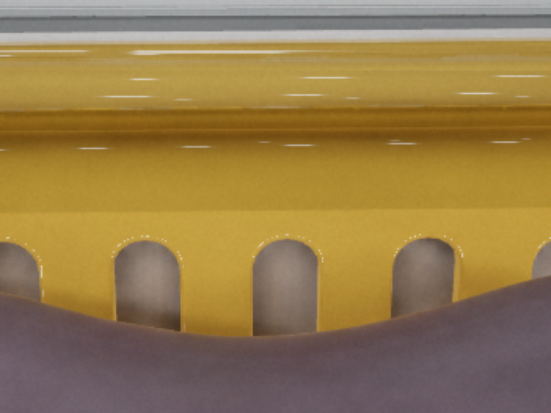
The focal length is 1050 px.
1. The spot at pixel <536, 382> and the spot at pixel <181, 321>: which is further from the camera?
The spot at pixel <181, 321>.
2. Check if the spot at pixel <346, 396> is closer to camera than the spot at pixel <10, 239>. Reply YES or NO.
YES.
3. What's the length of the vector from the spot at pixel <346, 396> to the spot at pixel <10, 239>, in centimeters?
5.5 centimeters.
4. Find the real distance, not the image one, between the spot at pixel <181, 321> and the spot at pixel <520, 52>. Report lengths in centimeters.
5.4 centimeters.
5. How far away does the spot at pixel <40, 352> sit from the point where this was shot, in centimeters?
8.4 centimeters.
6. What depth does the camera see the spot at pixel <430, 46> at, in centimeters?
9.7 centimeters.
